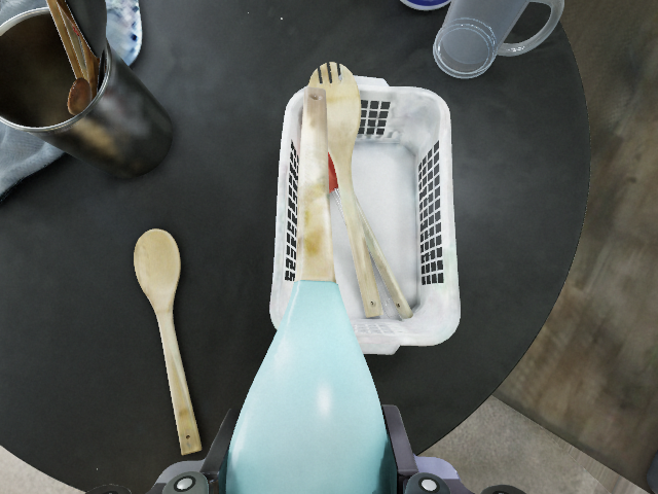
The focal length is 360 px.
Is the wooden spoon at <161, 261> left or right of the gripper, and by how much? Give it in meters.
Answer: Left by 0.225 m
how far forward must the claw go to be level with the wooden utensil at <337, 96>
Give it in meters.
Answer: 0.288 m
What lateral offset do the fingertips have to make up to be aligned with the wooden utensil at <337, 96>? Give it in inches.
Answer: Right by 0.6 in
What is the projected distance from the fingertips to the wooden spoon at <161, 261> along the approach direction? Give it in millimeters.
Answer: 349 mm
